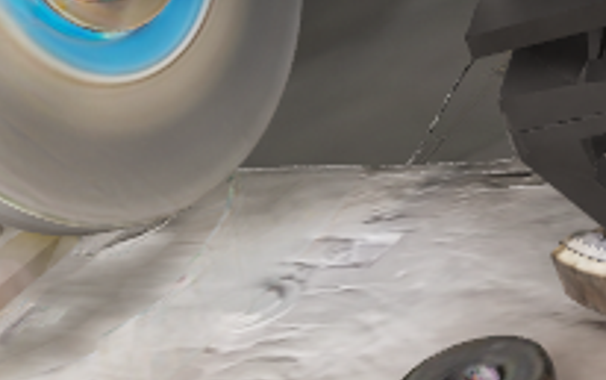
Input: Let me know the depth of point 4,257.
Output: 63.9 cm.
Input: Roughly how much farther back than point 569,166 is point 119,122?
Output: 11.2 cm.
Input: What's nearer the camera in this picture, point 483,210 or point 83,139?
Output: Point 83,139.
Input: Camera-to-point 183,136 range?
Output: 47.4 cm.
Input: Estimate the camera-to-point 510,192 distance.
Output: 53.5 cm.
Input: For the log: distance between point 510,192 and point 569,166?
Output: 19.5 cm.
